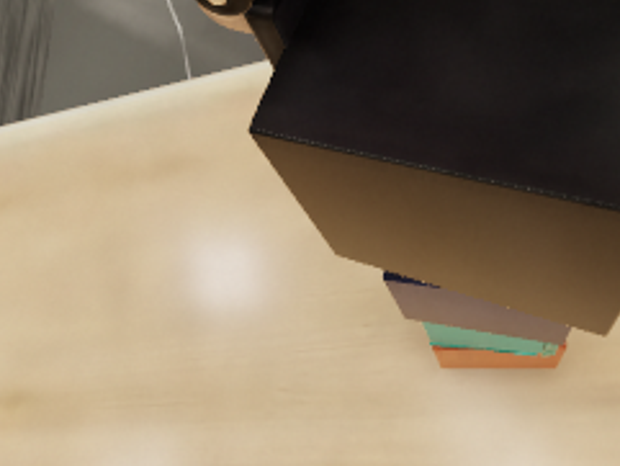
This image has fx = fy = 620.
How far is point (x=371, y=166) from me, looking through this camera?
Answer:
105 mm.
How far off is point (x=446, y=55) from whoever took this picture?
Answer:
105 mm.
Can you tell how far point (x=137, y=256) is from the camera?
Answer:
373 mm.
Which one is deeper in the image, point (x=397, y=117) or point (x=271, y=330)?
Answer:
Point (x=271, y=330).
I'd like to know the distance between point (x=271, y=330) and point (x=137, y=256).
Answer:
101 mm.
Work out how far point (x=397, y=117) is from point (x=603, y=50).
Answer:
31 mm.
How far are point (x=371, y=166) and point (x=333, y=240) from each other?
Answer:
55 mm.
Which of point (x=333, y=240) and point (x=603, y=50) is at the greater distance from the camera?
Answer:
Point (x=333, y=240).
